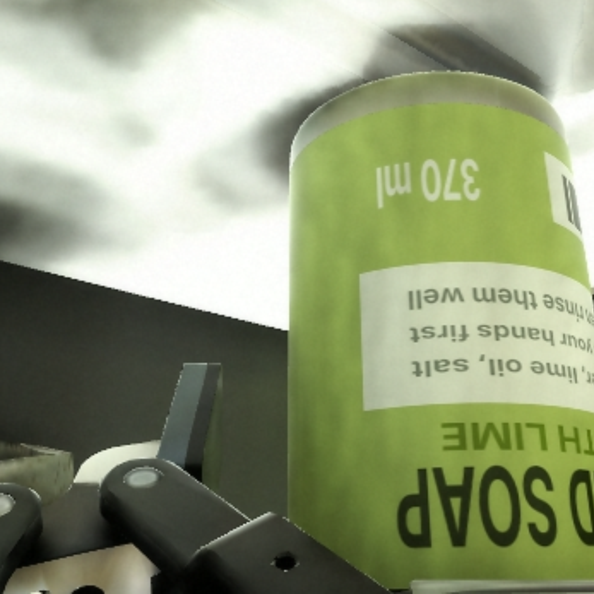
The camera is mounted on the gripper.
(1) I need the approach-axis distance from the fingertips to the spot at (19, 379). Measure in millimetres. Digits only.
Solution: 84
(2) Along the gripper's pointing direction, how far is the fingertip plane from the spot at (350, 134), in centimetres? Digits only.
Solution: 1.3
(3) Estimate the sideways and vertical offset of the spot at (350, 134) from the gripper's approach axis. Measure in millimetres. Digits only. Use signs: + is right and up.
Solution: -16, 51
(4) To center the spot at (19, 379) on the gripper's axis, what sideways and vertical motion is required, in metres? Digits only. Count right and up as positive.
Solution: -0.116, -0.038
